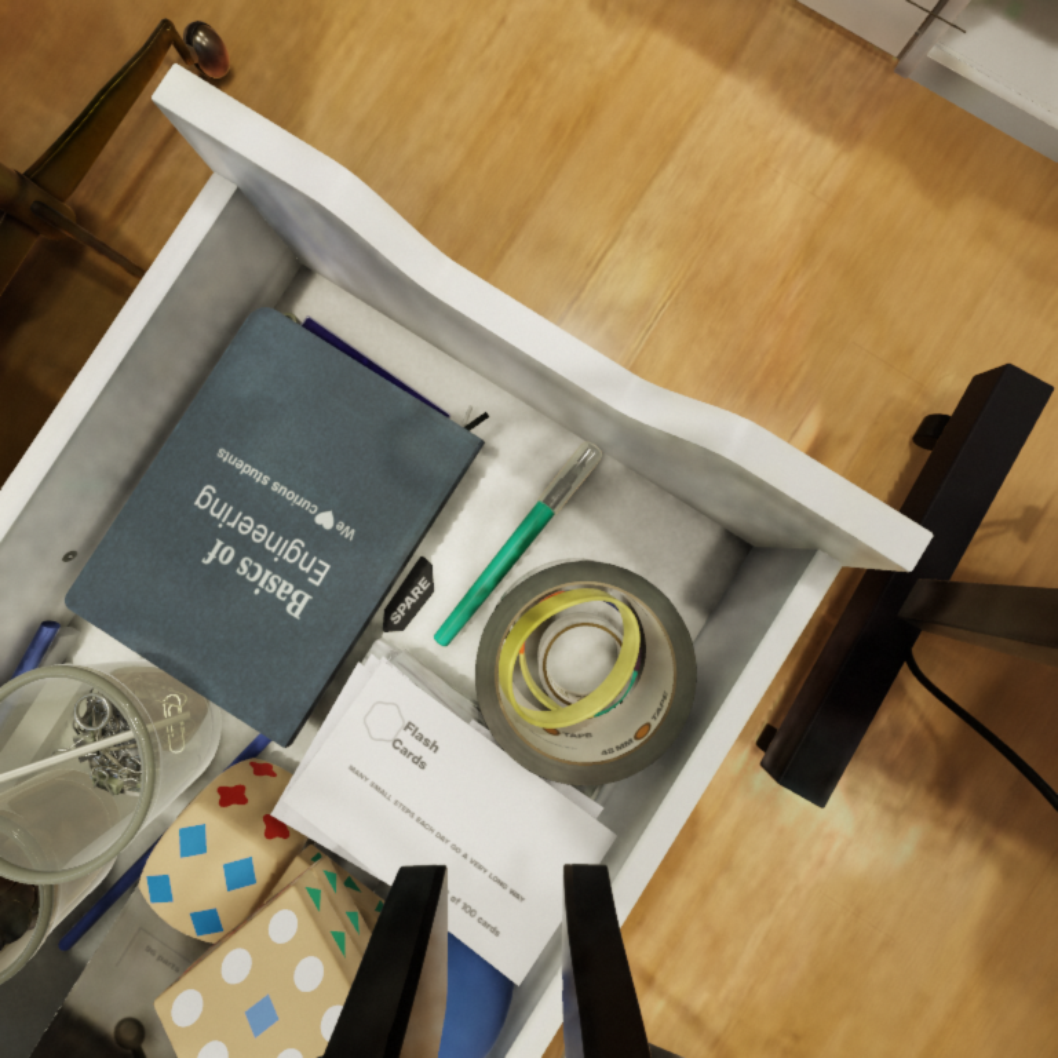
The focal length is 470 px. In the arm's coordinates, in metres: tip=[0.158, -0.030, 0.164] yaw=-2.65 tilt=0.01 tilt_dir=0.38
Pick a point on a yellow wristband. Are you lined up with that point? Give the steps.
Yellow wristband: pixel (531, 620)
Where the gripper would land: (525, 645)
Error right in the picture ≈ 0.003 m
Error up in the picture ≈ 0.023 m
Picture right, in the arm's axes = (cos(yaw), sin(yaw)) = (cos(-2.65), sin(-2.65)) = (-0.882, -0.472)
Picture up, in the arm's axes = (-sin(yaw), cos(yaw)) = (0.472, -0.882)
Move = error right × picture right + error up × picture up = 0.003 × (-0.882, -0.472) + 0.023 × (0.472, -0.882) = (0.008, -0.022) m
Target = tip + move = (0.158, -0.030) + (0.008, -0.022) = (0.166, -0.052) m
Length of the move = √(0.008² + (-0.022)²) = 0.023 m
Lined up (within 0.02 m)? 0.023 ≥ 0.02, so no
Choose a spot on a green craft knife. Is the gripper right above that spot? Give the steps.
Green craft knife: pixel (522, 537)
Where the gripper would land: (525, 645)
Error right in the picture ≈ -0.001 m
Error up in the picture ≈ 0.059 m
Picture right, in the arm's axes = (cos(yaw), sin(yaw)) = (cos(-2.65), sin(-2.65)) = (-0.882, -0.472)
Picture up, in the arm's axes = (-sin(yaw), cos(yaw)) = (0.472, -0.882)
Move = error right × picture right + error up × picture up = -0.001 × (-0.882, -0.472) + 0.059 × (0.472, -0.882) = (0.029, -0.052) m
Target = tip + move = (0.158, -0.030) + (0.029, -0.052) = (0.187, -0.082) m
Length of the move = √(0.029² + (-0.052)²) = 0.060 m
Lined up (within 0.02 m)? 0.060 ≥ 0.02, so no
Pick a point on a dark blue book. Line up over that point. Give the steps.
Dark blue book: pixel (334, 460)
Where the gripper would land: (525, 645)
Error right in the picture ≈ -0.093 m
Error up in the picture ≈ 0.097 m
Picture right, in the arm's axes = (cos(yaw), sin(yaw)) = (cos(-2.65), sin(-2.65)) = (-0.882, -0.472)
Picture up, in the arm's axes = (-sin(yaw), cos(yaw)) = (0.472, -0.882)
Move = error right × picture right + error up × picture up = -0.093 × (-0.882, -0.472) + 0.097 × (0.472, -0.882) = (0.128, -0.042) m
Target = tip + move = (0.158, -0.030) + (0.128, -0.042) = (0.286, -0.072) m
Length of the move = √(0.128² + (-0.042)²) = 0.135 m
Already lined up (within 0.02 m)? 0.135 ≥ 0.02, so no
